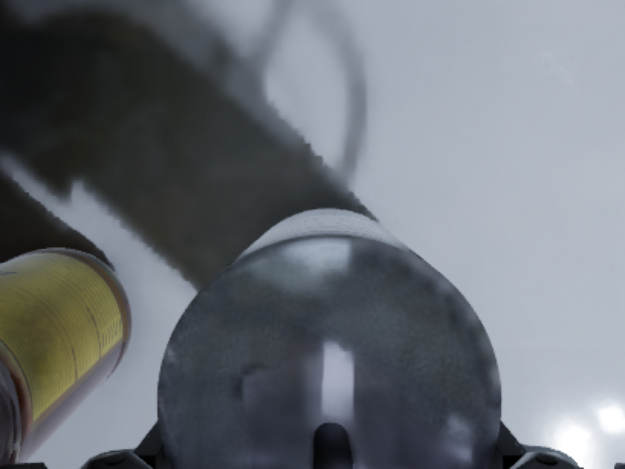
Tell me the distance from the camera to the spot at pixel (420, 371). I need it in cm.
Answer: 14.7
Depth estimate for the spot at pixel (288, 287), please. I need it in cm.
Answer: 14.6
Estimate how far from the lens the spot at pixel (294, 265) is. I need it in cm.
Answer: 14.5
Is the spot at pixel (110, 329) nearer the camera than the spot at pixel (118, 463) is? (yes/no)
Answer: No
Tell me the distance between the spot at pixel (437, 356) and the spot at pixel (77, 379). I need it in cm.
Answer: 14.0
If I'm looking through this camera, how far away is the spot at pixel (77, 379) (cm)?
Answer: 22.1
Depth estimate for the spot at pixel (437, 356), please. I need it in cm.
Answer: 14.6
